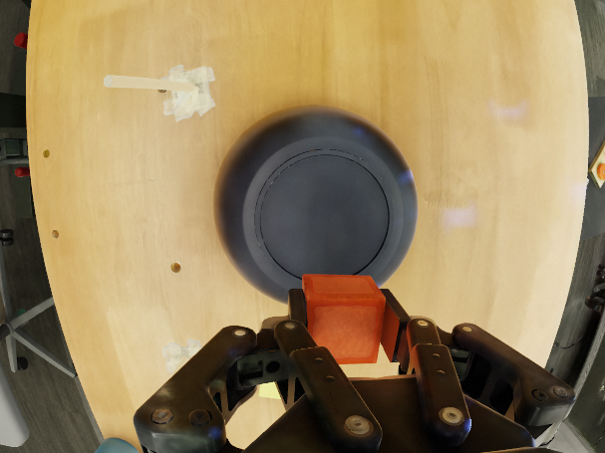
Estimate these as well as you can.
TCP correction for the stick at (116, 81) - 4.9 inches left, then 4.9 inches up
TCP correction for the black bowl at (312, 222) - 0.4 inches left, then 1.2 inches up
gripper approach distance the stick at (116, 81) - 1.1 inches
